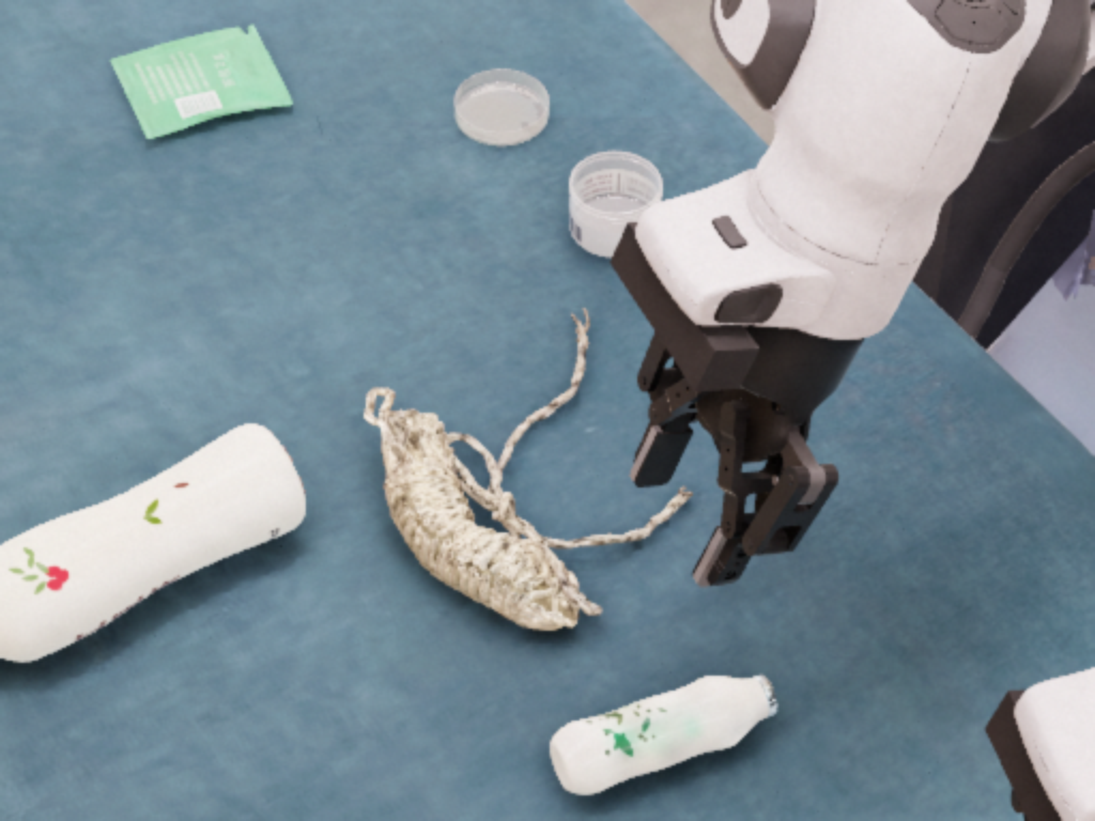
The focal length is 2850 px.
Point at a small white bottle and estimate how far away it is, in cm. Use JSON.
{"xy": [736, 706], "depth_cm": 146.1}
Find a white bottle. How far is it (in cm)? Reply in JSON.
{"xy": [116, 550], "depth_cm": 149.8}
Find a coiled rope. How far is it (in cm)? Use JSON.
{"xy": [415, 454], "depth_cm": 157.0}
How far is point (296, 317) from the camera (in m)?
1.689
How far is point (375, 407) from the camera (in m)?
1.642
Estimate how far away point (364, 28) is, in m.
1.863
